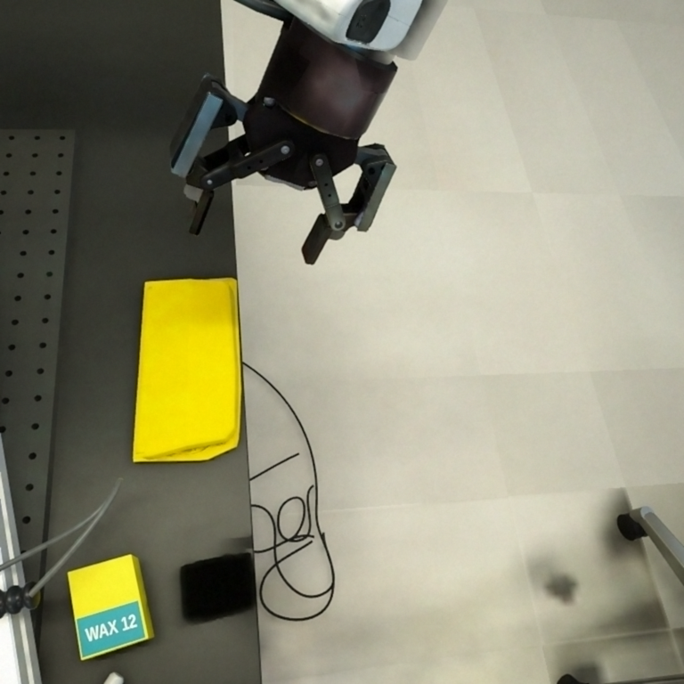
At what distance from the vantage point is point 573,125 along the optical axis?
6.119 ft

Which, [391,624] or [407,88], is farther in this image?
[407,88]

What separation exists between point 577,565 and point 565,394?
0.405 meters

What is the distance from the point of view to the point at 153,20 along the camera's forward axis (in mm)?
728

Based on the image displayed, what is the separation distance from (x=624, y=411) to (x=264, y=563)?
96.3 centimetres

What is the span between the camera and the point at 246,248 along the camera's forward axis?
145.1 cm

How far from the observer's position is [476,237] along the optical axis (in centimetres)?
158.3

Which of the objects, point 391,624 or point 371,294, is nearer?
point 391,624

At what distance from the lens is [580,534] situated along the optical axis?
1.238m

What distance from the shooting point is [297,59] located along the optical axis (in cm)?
31.6

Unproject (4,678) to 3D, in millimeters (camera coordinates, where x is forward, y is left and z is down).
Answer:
(350, 216, 215)

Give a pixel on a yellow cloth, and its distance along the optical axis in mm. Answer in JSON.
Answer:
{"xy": [181, 368], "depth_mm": 499}

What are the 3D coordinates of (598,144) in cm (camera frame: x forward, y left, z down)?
(183.9, -85.8, -66.1)

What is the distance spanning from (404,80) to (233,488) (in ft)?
5.653

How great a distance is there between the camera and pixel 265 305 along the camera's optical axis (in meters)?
1.383

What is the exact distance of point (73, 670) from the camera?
401mm

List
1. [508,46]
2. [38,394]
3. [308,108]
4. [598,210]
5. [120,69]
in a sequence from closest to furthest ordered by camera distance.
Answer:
[308,108] < [38,394] < [120,69] < [598,210] < [508,46]

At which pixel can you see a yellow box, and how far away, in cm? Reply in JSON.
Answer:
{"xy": [115, 605], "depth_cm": 39.8}

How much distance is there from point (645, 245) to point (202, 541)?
5.443 ft
